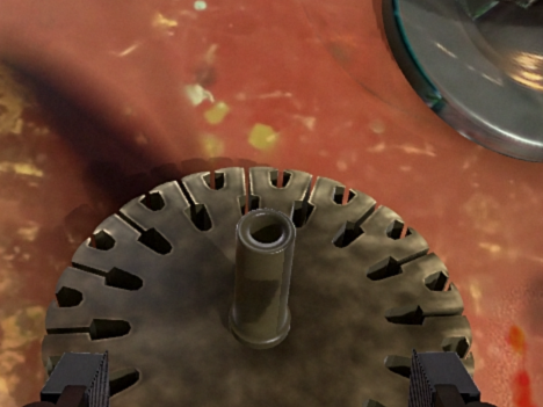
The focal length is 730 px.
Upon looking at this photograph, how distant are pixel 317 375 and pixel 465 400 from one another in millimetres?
85

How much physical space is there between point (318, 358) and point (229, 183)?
0.074 m

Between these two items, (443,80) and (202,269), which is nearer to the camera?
(202,269)

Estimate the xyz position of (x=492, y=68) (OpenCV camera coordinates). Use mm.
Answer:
(100, -61, 330)

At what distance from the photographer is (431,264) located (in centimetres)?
24.3

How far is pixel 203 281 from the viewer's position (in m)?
0.234

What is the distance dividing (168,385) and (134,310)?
1.10 inches

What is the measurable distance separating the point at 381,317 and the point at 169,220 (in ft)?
0.255

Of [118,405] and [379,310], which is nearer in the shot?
[118,405]

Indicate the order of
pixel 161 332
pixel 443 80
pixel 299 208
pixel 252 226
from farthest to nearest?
pixel 443 80 > pixel 299 208 > pixel 161 332 > pixel 252 226

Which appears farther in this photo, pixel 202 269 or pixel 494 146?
pixel 494 146

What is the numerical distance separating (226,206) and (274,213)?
63 millimetres

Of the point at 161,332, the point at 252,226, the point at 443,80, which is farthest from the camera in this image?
the point at 443,80

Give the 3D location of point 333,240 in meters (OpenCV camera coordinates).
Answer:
(0.021, 0.013, 0.250)

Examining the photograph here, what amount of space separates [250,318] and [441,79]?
0.165 metres

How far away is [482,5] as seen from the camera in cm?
33.0

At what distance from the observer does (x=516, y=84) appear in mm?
331

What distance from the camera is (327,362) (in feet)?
0.714

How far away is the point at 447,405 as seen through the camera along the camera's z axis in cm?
12.9

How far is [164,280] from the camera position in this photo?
0.233 m

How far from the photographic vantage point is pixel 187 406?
20.7 centimetres

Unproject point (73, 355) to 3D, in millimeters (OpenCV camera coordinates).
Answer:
(-40, 30, 146)

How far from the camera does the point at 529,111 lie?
328 millimetres
